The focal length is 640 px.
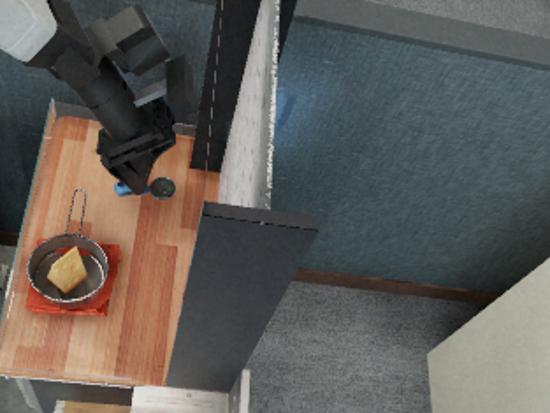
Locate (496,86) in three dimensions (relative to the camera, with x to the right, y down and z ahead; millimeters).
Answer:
(336, -179, 994)

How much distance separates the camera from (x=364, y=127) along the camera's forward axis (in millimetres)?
1081

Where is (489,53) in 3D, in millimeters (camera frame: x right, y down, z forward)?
(305, -215, 935)

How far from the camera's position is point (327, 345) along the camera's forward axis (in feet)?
4.862

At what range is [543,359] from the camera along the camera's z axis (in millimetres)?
1032

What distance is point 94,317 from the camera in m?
0.823

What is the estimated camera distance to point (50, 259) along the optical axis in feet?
2.774

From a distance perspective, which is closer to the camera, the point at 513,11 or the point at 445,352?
the point at 445,352

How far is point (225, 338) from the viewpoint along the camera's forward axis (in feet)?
2.122

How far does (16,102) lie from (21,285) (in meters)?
0.365

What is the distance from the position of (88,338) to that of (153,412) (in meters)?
0.127

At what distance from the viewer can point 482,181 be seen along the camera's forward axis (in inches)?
47.23

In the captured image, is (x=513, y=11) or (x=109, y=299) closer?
(x=109, y=299)

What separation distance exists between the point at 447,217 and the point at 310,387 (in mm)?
486

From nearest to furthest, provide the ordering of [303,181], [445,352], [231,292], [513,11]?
[231,292], [303,181], [445,352], [513,11]

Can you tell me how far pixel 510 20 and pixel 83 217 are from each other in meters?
1.868

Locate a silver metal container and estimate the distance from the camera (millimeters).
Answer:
(79, 297), 793 millimeters

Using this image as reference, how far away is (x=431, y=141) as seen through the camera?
1.106 metres
